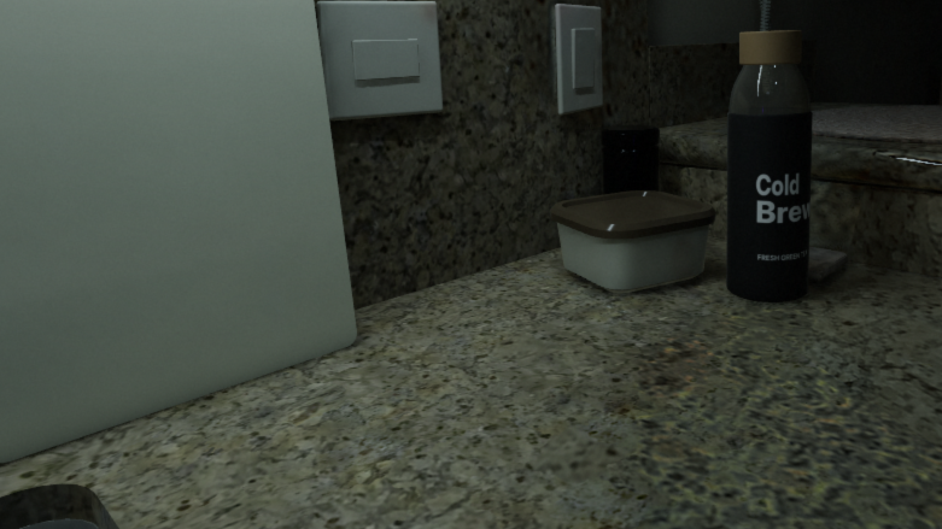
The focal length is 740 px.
Prompt: gripper aperture needed for the bottle at [764, 269]? Reply in plain English.
Response: To fit around the bottle at [764, 269], the fingers should spread 6.9 cm.

Prompt: Which one is less deep in the scene, the round placemat at [899, 123] or the food box at [632, 225]? Reply in plain English.
Response: Between the round placemat at [899, 123] and the food box at [632, 225], the one more in the foreground is the food box.

Prompt: How long is the bottle at [764, 269], measured along its longest visible side? Reply in plain English.
Response: The estimated length of the bottle at [764, 269] is 20.1 cm.

